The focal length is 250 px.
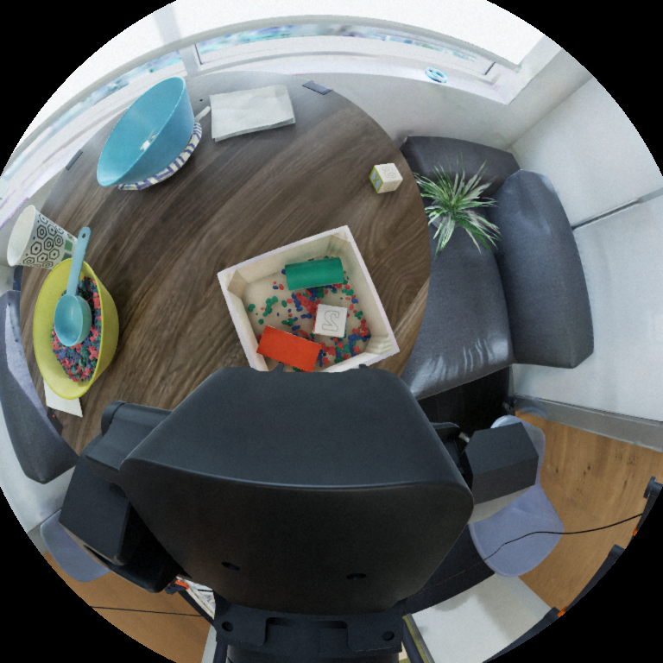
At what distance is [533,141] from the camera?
776 millimetres

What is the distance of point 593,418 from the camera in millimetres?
779

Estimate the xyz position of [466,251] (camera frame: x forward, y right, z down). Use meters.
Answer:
(0.985, 0.608, -0.359)

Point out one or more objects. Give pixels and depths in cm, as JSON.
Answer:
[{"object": "patterned paper cup", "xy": [65, 246], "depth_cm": 20.9}, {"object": "wooden box", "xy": [237, 282], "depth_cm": 23.5}, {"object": "blue bowl", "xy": [123, 154], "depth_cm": 22.0}, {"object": "yellow bowl", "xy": [109, 344], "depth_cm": 21.3}, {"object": "potted plant", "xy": [442, 210], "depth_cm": 85.3}, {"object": "red block", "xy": [300, 350], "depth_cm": 24.7}]

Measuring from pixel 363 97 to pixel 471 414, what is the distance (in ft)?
5.993

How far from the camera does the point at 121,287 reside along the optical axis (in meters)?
0.255

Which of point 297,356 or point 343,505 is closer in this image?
point 343,505

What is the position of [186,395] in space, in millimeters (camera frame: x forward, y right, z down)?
(264, -176, 78)

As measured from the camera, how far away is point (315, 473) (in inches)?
0.87

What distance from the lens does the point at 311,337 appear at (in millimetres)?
278

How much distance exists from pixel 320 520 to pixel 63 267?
0.401m

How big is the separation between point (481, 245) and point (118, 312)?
129.7 centimetres

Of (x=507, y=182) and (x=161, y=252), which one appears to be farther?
(x=507, y=182)

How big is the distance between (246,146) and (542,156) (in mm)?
1504

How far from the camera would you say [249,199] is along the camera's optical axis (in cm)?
27.9

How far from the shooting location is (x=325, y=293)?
0.278 meters

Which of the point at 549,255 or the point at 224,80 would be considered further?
the point at 549,255

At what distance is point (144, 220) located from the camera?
0.260m
